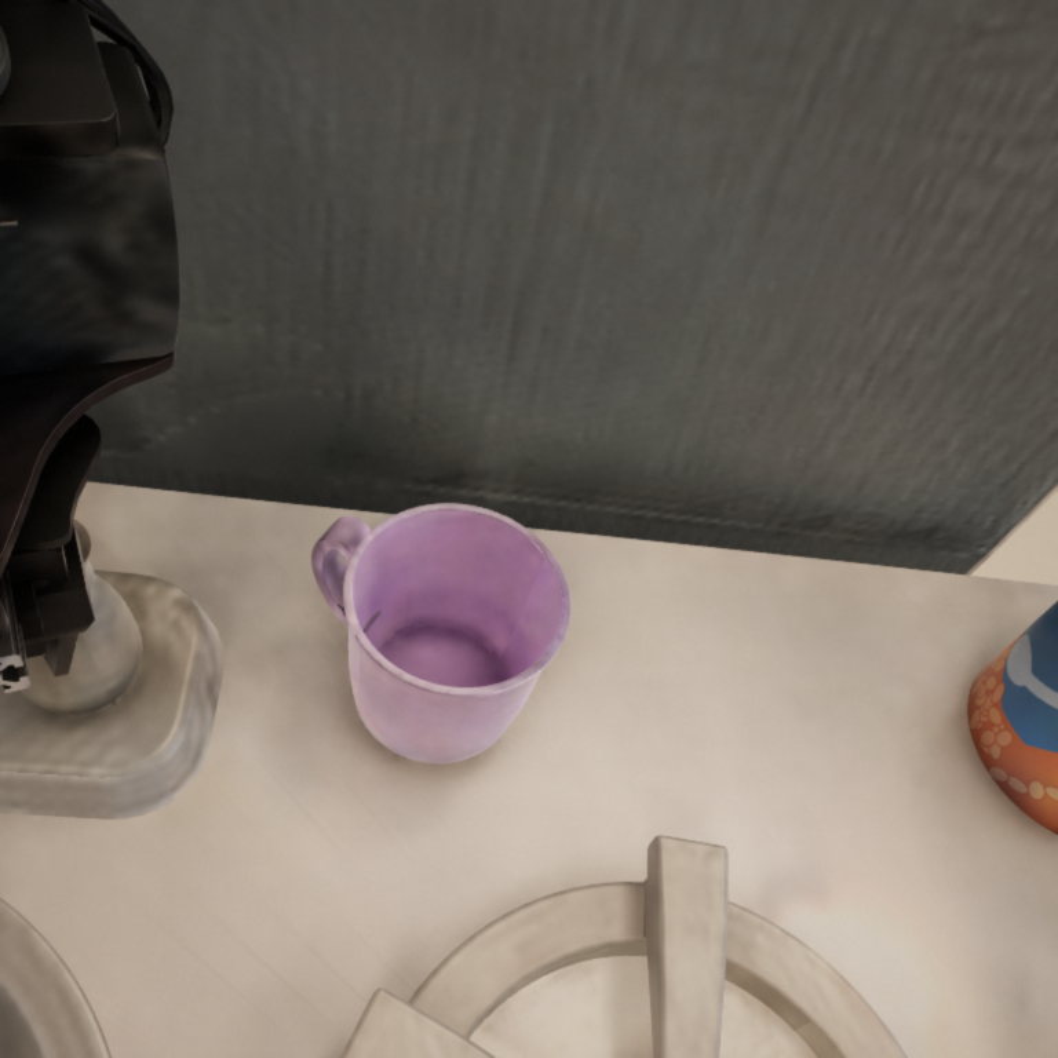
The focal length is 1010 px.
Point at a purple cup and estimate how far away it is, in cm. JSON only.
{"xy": [422, 627], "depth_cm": 27.4}
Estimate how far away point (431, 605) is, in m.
0.27
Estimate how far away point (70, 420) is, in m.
0.15
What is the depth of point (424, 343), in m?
0.32
